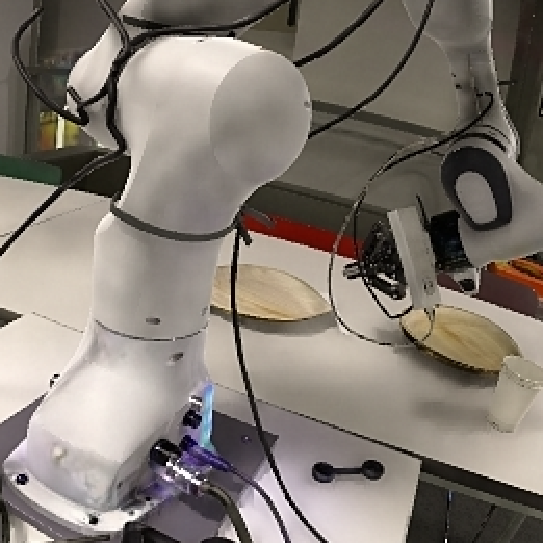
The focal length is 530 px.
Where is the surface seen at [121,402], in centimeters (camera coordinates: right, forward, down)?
(-12.4, 42.1, 10.9)

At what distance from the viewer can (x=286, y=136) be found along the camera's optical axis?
343 millimetres

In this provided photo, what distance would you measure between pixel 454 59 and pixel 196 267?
0.470 meters

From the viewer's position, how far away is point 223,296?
984 mm

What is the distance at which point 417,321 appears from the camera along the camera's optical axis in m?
1.029

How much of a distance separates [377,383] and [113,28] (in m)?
0.622

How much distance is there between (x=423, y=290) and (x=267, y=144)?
0.412 m

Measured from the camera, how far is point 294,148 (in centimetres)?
35.8

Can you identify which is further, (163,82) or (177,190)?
(177,190)

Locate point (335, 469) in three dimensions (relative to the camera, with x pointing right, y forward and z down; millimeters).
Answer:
(75, 549, 210)

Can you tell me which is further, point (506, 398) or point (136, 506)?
point (506, 398)

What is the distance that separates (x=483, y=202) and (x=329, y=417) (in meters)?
0.341

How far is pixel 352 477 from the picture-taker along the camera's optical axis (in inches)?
21.75

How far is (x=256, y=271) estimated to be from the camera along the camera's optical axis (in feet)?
3.580

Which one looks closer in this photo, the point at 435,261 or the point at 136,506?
the point at 136,506

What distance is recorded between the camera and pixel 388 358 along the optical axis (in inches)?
35.09

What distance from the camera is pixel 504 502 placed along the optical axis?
0.689 metres

